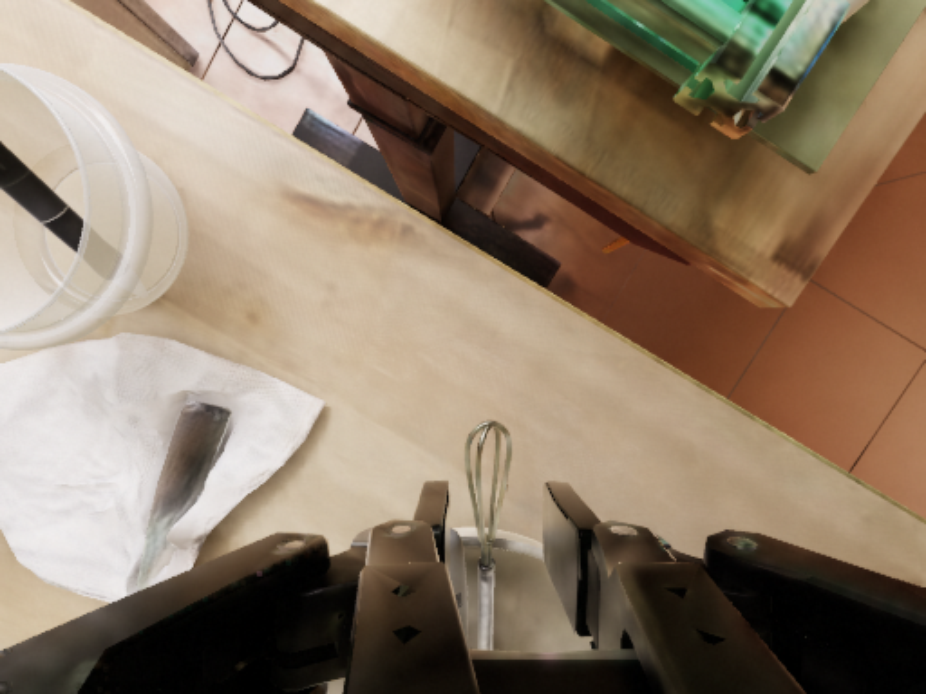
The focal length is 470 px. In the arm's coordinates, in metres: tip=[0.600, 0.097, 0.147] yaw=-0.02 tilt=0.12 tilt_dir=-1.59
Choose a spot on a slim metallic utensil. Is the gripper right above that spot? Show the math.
Slim metallic utensil: at (489, 539)
Spot straight below the gripper: (482, 433)
Gap right in the picture ≈ -0.001 m
Gap up in the picture ≈ -0.020 m
Picture right, in the arm's axes = (cos(yaw), sin(yaw)) = (cos(-0.02), sin(-0.02)) = (1.000, -0.020)
Picture up, in the arm's axes = (-sin(yaw), cos(yaw)) = (0.020, 1.000)
Move = gap right × picture right + gap up × picture up = -0.001 × (1.000, -0.020) + (-0.020) × (0.020, 1.000) = (-0.001, -0.020) m
Goal = tip + move = (0.600, 0.097) + (-0.001, -0.020) = (0.599, 0.077) m
Distance to move = √((-0.001)² + (-0.020)²) = 0.02002 m
Lined up (within 0.02 m)? 0.02002 ≥ 0.02, so no
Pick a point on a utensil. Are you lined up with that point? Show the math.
Utensil: at (174, 479)
Spot straight below the gripper: (482, 433)
Gap right in the picture ≈ -0.137 m
Gap up in the picture ≈ -0.018 m
Picture right, in the arm's axes = (cos(yaw), sin(yaw)) = (cos(-0.02), sin(-0.02)) = (1.000, -0.020)
Picture up, in the arm's axes = (-sin(yaw), cos(yaw)) = (0.020, 1.000)
Move = gap right × picture right + gap up × picture up = -0.137 × (1.000, -0.020) + (-0.018) × (0.020, 1.000) = (-0.137, -0.015) m
Goal = tip + move = (0.600, 0.097) + (-0.137, -0.015) = (0.463, 0.082) m
Distance to move = √((-0.137)² + (-0.015)²) = 0.138 m
Lined up (within 0.02 m)? 0.138 ≥ 0.02, so no
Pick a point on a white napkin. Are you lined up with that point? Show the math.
White napkin: at (100, 431)
Spot straight below the gripper: (482, 433)
Gap right in the picture ≈ -0.176 m
Gap up in the picture ≈ 0.001 m
Picture right, in the arm's axes = (cos(yaw), sin(yaw)) = (cos(-0.02), sin(-0.02)) = (1.000, -0.020)
Picture up, in the arm's axes = (-sin(yaw), cos(yaw)) = (0.020, 1.000)
Move = gap right × picture right + gap up × picture up = -0.176 × (1.000, -0.020) + 0.001 × (0.020, 1.000) = (-0.176, 0.005) m
Goal = tip + move = (0.600, 0.097) + (-0.176, 0.005) = (0.424, 0.102) m
Distance to move = √((-0.176)² + 0.005²) = 0.176 m
Lined up (within 0.02 m)? 0.176 ≥ 0.02, so no
